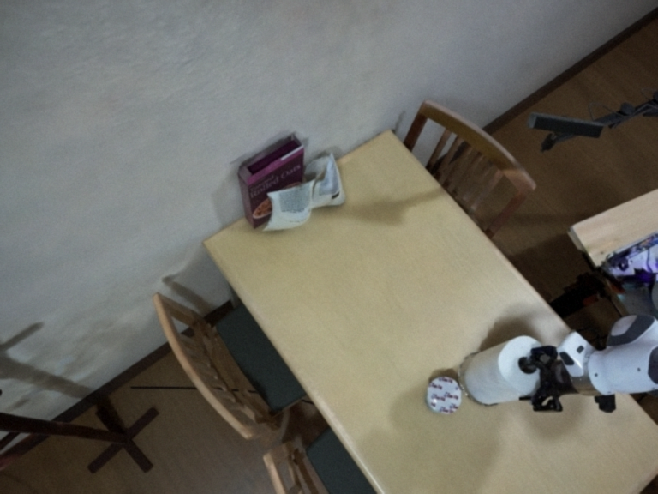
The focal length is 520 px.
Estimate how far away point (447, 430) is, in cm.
145.0
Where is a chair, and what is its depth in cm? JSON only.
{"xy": [260, 355], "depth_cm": 179.5}
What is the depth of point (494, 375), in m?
1.273
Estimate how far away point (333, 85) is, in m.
1.406
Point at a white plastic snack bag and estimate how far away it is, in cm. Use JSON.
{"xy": [328, 189], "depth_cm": 158.2}
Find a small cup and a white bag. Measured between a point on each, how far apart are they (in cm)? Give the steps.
Small cup: pixel (445, 393), depth ~ 141.1 cm
White bag: pixel (292, 215), depth ~ 154.3 cm
Gap in the image plane ~ 64.4 cm
Depth gap = 154.3 - 141.1 = 13.2 cm
Straight-line distance = sqrt(gap in the image plane**2 + depth gap**2) = sqrt(64.4**2 + 13.2**2) = 65.7 cm
